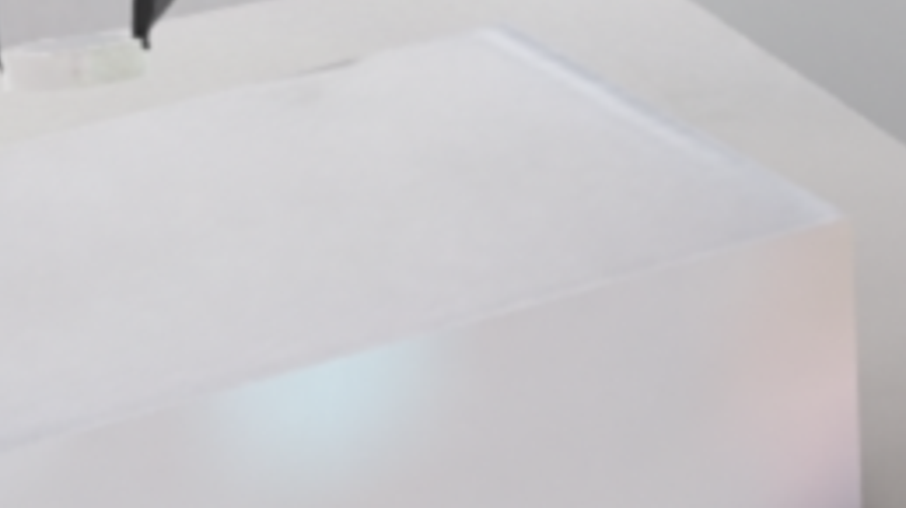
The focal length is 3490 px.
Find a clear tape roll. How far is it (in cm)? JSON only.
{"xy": [33, 57], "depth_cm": 106.8}
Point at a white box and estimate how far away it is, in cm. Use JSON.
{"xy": [267, 376], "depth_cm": 107.2}
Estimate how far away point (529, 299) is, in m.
1.109
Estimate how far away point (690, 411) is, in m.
1.148
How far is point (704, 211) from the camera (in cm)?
116.2
